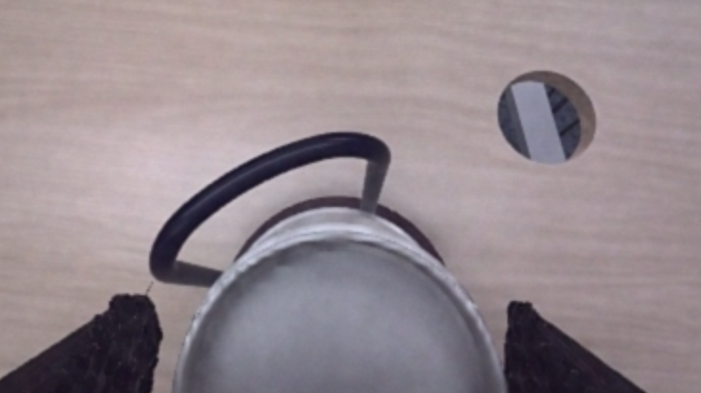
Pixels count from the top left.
To center the gripper's aim on the cup holder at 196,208, which vertical direction in the camera picture?
Answer:
Up
How far forward until the jaws are level with the cup holder?
Answer:
2cm
In this wrist-cam shot, is the cup holder right of the fingers?
Answer:
Nope
Is point 121,184 found on the right side of the jaws from the camera's view?
Answer:
Nope
how far ahead along the gripper direction is point 121,184
Answer:
14cm
